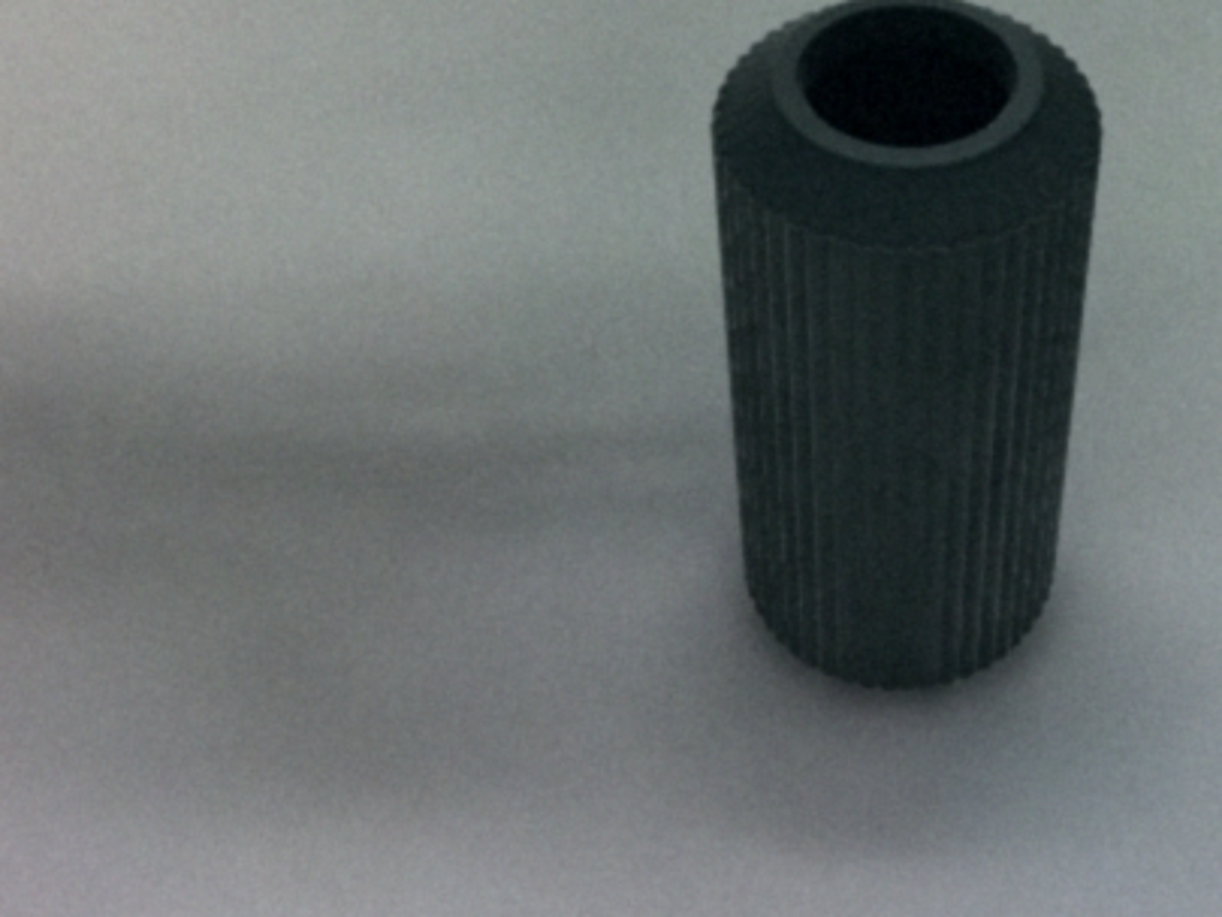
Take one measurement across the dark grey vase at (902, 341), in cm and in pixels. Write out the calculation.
Real span ≈ 9.2 cm
Edges: (727, 354), (1082, 328)
Span in the image = √((1082 − 727)² + (354 − 328)²) = 356 px
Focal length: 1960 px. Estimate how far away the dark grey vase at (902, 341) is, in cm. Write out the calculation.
Distance from the camera = focal length × real span / span in the image = 1960 × 9.2 / 356 = 50.7 cm
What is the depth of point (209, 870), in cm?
53.1
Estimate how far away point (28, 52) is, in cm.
78.0
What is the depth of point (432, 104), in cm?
76.0
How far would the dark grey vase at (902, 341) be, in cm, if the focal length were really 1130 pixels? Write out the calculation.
Distance from the camera = focal length × real span / span in the image = 1130 × 9.2 / 356 = 29.2 cm
